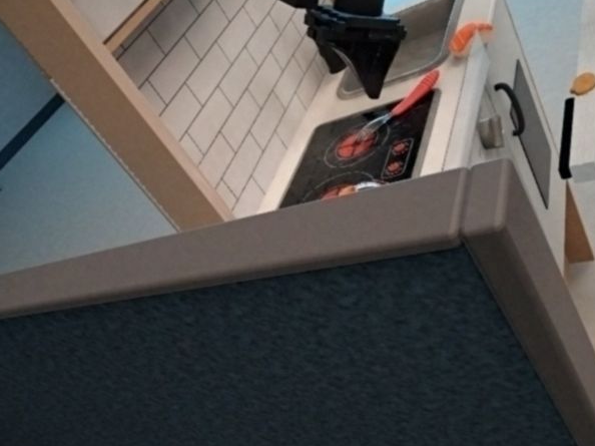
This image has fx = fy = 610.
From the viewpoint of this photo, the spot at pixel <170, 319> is 36.2 cm away.
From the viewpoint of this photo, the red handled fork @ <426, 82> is 78.9 cm away.
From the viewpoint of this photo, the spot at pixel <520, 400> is 32.5 cm away.
